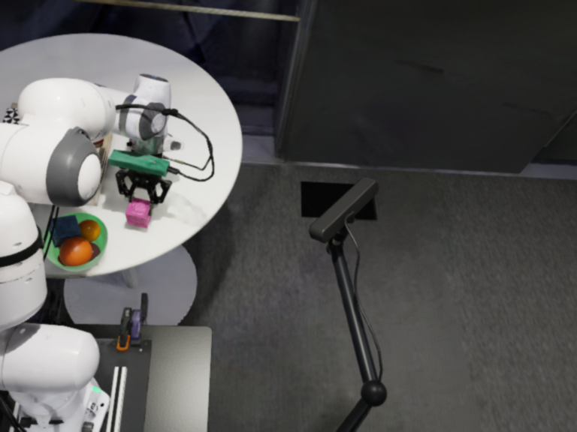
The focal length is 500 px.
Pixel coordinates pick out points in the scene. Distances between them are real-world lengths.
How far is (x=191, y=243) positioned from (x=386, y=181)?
3.894 ft

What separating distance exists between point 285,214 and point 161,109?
1697mm

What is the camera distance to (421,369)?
2.354m

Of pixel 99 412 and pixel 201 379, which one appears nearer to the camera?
pixel 99 412

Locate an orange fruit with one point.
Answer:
(68, 251)

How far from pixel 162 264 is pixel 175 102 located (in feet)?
3.477

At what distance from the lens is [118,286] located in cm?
234.0

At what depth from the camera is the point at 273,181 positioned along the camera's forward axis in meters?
2.804

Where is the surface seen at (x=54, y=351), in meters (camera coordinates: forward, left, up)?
(0.791, 0.370, -0.214)

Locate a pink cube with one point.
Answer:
(138, 219)

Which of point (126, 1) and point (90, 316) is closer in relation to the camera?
point (126, 1)

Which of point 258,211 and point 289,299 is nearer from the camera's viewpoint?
point 289,299

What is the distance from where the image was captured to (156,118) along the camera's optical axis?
3.603 feet

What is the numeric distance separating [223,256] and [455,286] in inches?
47.91

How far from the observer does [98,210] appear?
1.351m

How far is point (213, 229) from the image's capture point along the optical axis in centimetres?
258.8

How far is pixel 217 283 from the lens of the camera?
243.5cm

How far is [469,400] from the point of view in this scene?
7.574 ft

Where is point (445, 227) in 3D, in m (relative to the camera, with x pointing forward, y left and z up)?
(2.810, -0.884, -0.065)
